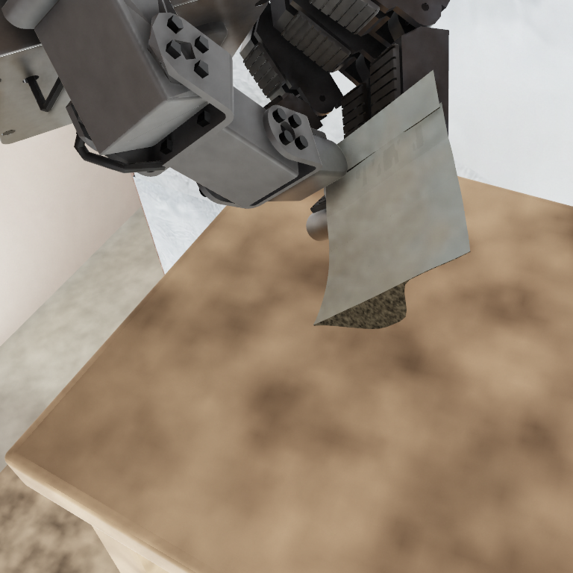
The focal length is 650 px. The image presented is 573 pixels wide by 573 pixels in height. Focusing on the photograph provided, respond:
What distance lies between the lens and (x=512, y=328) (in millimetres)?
326

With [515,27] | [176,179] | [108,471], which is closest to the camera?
[108,471]

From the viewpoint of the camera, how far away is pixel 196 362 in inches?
12.91

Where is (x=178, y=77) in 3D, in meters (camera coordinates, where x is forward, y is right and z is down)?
(0.155, -0.026, -0.050)

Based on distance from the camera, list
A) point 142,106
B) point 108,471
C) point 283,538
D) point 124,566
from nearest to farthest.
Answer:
point 142,106 < point 283,538 < point 108,471 < point 124,566

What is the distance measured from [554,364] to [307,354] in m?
0.119

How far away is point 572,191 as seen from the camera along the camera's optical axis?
585 mm

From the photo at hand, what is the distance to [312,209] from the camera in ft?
0.885

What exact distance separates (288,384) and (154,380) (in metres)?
0.067

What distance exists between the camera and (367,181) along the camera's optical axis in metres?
0.210

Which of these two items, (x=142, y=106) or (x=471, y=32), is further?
(x=471, y=32)

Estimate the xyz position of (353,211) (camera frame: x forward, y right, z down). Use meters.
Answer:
(0.213, 0.022, -0.025)

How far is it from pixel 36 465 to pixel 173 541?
0.254 ft

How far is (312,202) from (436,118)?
21.2cm

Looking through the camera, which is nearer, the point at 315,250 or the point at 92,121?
the point at 92,121

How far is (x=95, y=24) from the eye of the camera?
0.158 meters

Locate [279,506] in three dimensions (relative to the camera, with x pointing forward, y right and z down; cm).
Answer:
(27.4, -0.3, 9.3)

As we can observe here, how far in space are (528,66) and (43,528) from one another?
1.301m

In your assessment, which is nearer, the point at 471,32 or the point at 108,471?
the point at 108,471

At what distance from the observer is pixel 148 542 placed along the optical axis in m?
0.270

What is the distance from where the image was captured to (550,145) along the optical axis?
0.564 m

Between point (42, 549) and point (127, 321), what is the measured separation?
1.196 metres

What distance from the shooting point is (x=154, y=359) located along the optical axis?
1.088 feet
